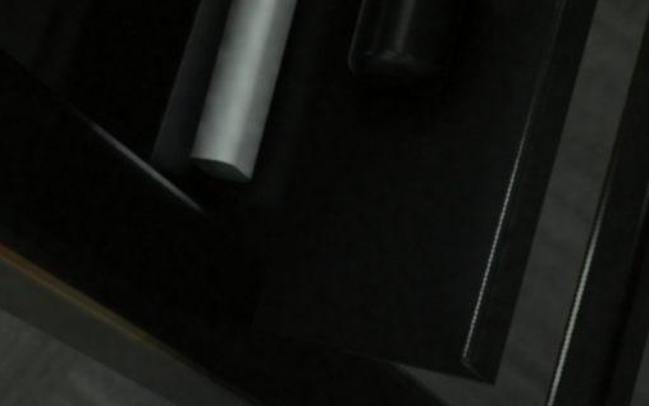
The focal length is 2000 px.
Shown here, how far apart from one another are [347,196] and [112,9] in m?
0.065

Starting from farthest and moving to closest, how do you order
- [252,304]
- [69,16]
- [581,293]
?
[581,293] > [252,304] > [69,16]

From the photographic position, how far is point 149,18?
1.049 ft

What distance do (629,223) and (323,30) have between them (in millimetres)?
305

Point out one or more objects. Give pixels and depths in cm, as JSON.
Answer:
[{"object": "marker", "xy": [419, 19], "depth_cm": 34.1}]

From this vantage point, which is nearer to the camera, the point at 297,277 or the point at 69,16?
the point at 69,16

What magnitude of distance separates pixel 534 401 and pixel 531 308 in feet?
0.146

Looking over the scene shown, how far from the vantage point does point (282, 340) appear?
367 mm

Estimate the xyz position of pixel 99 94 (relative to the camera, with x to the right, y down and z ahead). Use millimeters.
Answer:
(-35, -17, 310)

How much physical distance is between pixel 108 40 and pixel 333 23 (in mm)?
67

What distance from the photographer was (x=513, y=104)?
34.9 cm

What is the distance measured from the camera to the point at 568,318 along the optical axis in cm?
65.0

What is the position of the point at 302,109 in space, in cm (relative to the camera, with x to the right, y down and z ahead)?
(-0.4, -1.7, 36.3)

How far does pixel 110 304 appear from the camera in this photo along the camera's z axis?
1.010 ft

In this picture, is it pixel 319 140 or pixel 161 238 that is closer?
pixel 161 238

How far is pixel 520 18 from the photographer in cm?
35.4

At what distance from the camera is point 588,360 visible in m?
0.642

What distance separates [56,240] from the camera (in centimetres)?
28.6
